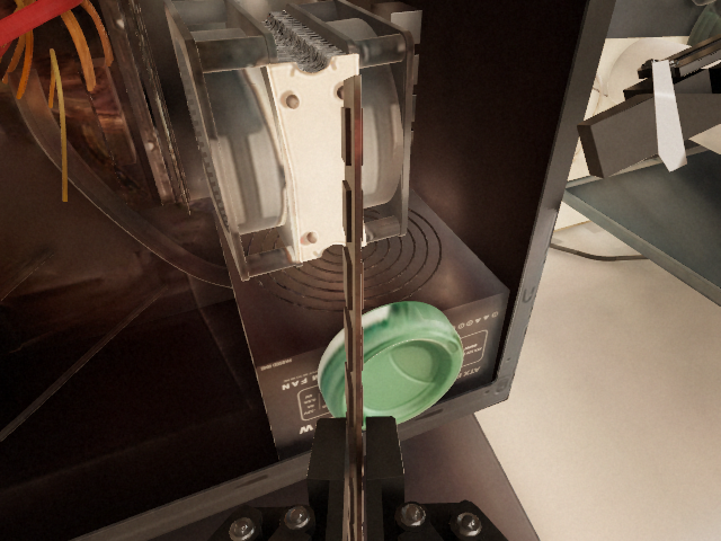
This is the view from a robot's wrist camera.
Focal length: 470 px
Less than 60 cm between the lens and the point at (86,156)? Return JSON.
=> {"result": true}
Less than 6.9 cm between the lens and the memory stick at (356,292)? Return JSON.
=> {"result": false}
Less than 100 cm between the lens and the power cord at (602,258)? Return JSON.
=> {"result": true}
